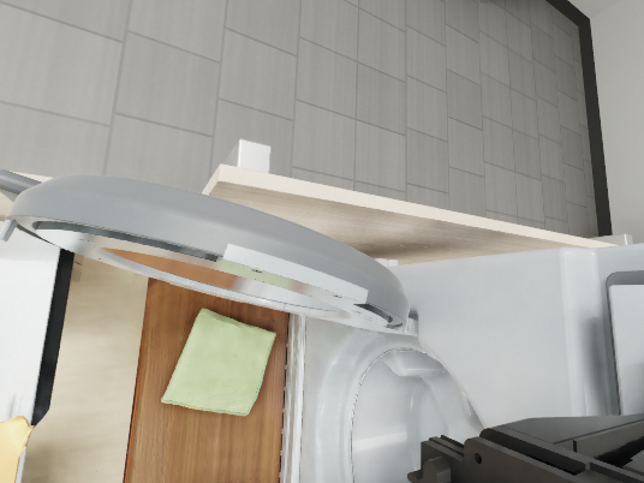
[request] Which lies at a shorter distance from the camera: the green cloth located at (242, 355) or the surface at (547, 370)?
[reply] the surface at (547, 370)
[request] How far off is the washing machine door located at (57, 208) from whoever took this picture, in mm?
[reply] about 156 millimeters
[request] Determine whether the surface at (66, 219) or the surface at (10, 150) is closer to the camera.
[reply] the surface at (66, 219)
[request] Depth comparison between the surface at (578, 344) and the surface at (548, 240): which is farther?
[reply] the surface at (548, 240)
